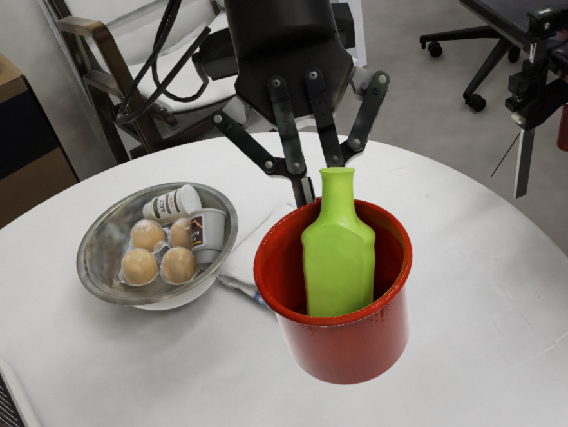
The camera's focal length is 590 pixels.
Query: I'm wondering how far the grey toy pepper shaker located at (x=202, y=242) is from the spot at (x=162, y=179). [inches] Answer in a sentence.
Result: The 3D distance between the spot at (x=162, y=179) and the grey toy pepper shaker located at (x=202, y=242) comes to 10 inches.
Query: What is the depth value of the grey toy pepper shaker located at (x=202, y=242) (inches)? Answer in a sentence.
Result: In this image, the depth of the grey toy pepper shaker located at (x=202, y=242) is roughly 28 inches.
Query: Next, the distance between the spot at (x=312, y=421) and the spot at (x=418, y=329). [inches] Answer in a sentence.
Result: The actual distance between the spot at (x=312, y=421) and the spot at (x=418, y=329) is close to 6 inches.
